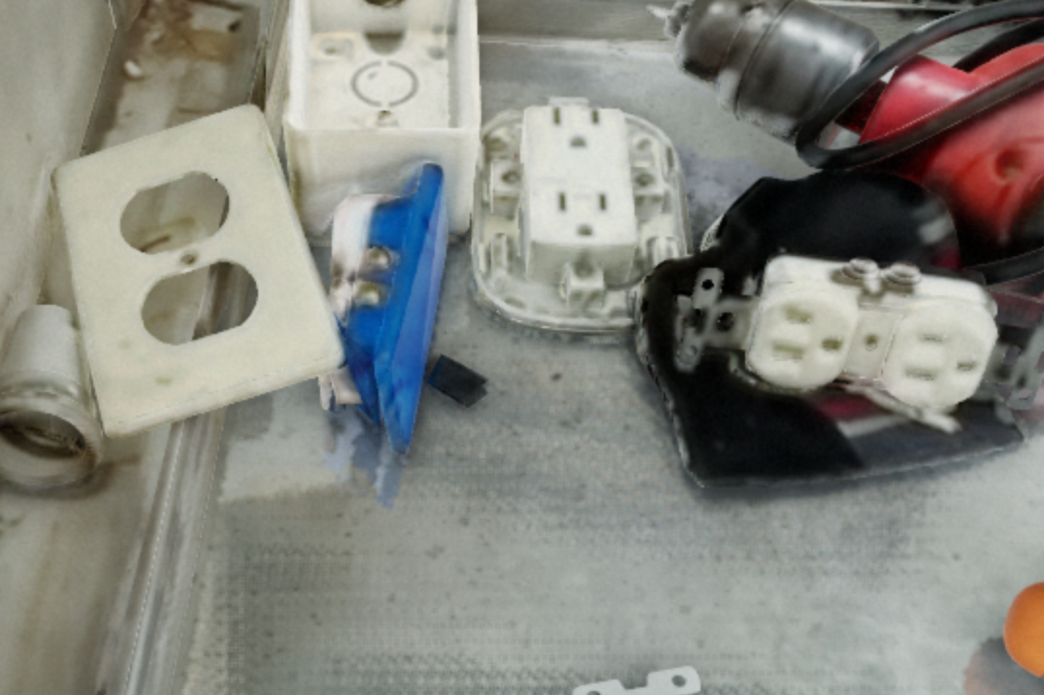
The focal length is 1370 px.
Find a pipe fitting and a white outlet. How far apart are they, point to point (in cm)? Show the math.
Pipe fitting: pixel (61, 441), depth ≈ 41.4 cm
White outlet: pixel (587, 241), depth ≈ 42.6 cm
Difference in the image plane ≈ 17.2 cm
Depth difference = 42.6 - 41.4 = 1.2 cm
Distance = √(difference in the image plane² + depth difference²) = √(17.2² + 1.2²) = 17.2 cm
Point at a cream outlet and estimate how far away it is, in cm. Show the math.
Pixel: (864, 321)
Opposite edges: (866, 387), (882, 262)
Size in the image = √((882 - 866)² + (387 - 262)²) = 126 px
Physical size ≈ 3.7 cm
Depth = focal length · physical size / size in the image = 1370 · 3.7 / 126 = 40.2 cm
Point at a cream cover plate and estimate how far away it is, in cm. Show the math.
Pixel: (257, 356)
Opposite edges: (78, 304), (304, 233)
Size in the image = √((304 - 78)² + (304 - 233)²) = 237 px
Physical size ≈ 7.1 cm
Depth = focal length · physical size / size in the image = 1370 · 7.1 / 237 = 41.0 cm
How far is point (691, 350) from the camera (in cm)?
42.2
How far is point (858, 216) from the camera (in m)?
0.423
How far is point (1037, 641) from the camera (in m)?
0.355
